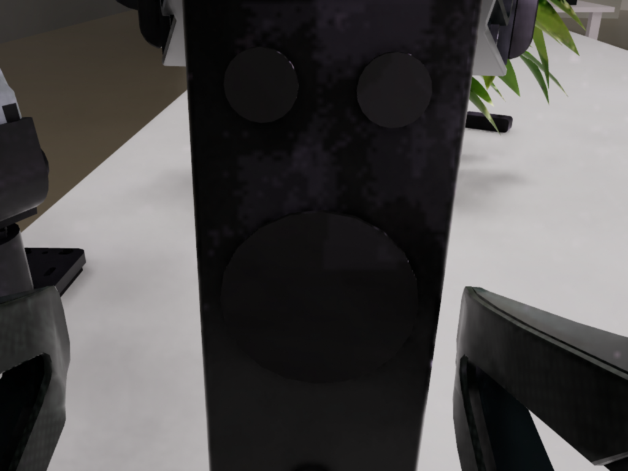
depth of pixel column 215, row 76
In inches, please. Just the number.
2.8
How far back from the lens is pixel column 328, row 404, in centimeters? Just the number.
9.2
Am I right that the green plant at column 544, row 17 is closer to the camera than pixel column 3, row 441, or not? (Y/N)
N
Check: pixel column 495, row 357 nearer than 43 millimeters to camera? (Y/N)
N
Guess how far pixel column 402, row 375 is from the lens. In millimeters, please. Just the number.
90
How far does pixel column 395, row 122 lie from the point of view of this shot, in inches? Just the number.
2.9
